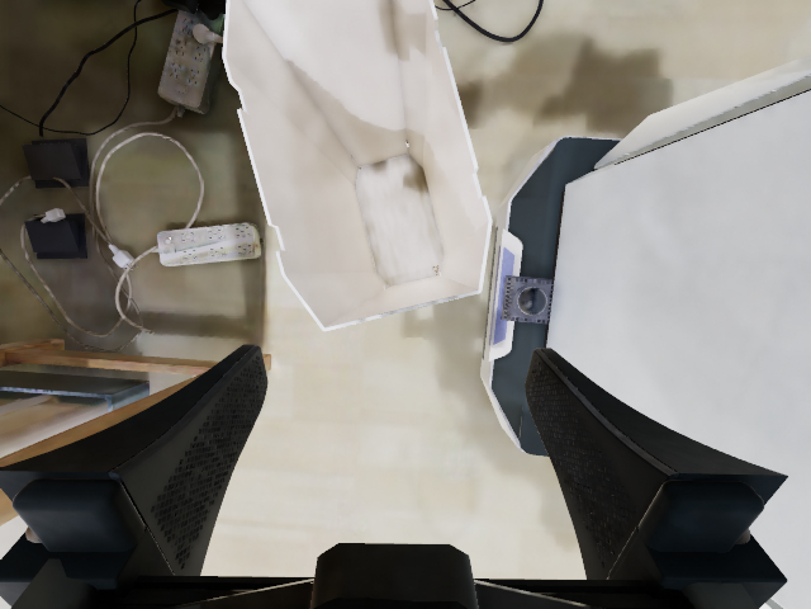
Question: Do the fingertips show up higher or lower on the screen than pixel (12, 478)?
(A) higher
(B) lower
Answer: (A)

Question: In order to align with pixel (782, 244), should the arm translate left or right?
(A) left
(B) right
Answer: (B)

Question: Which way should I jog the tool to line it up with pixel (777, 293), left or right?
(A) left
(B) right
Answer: (B)

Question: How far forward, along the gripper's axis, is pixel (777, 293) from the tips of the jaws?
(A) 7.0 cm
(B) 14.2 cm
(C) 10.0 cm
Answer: (C)

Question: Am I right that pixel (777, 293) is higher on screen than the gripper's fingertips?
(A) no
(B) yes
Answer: (B)

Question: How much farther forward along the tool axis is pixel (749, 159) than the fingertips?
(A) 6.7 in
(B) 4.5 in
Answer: (A)

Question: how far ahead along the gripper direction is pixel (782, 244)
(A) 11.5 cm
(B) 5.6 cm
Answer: (A)

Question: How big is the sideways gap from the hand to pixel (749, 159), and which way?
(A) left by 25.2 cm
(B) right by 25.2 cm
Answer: (B)

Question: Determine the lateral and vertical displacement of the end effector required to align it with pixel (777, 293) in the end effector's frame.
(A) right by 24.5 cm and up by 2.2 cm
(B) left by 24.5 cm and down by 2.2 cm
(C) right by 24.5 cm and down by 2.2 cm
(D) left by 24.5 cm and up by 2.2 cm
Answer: (C)

